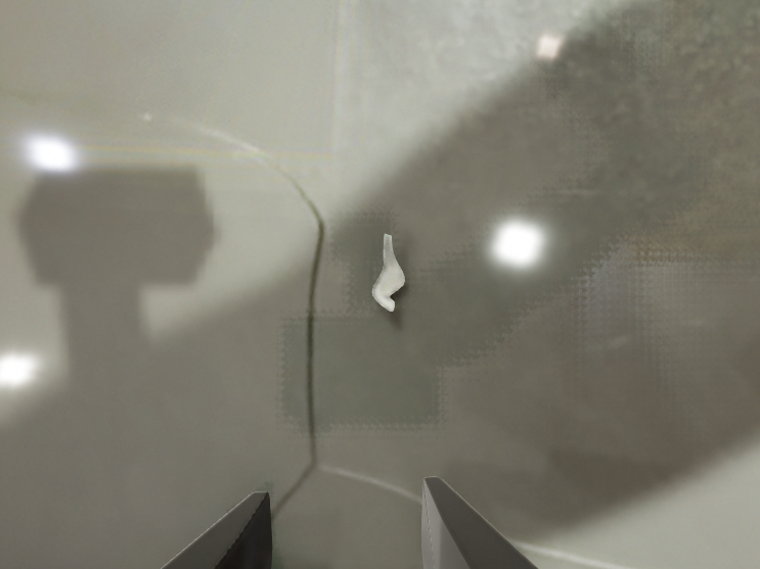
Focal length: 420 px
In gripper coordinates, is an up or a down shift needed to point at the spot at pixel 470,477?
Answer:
down
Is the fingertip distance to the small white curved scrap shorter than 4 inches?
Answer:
yes
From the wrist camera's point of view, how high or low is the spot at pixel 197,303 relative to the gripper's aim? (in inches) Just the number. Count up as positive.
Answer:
+0.9
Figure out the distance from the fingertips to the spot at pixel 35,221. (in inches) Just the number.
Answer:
4.9
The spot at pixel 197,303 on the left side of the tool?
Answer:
yes
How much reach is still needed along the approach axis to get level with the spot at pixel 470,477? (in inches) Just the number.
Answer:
1.8
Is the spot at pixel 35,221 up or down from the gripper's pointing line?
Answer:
up
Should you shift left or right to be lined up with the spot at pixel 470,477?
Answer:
right
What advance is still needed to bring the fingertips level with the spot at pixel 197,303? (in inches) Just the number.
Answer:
2.3
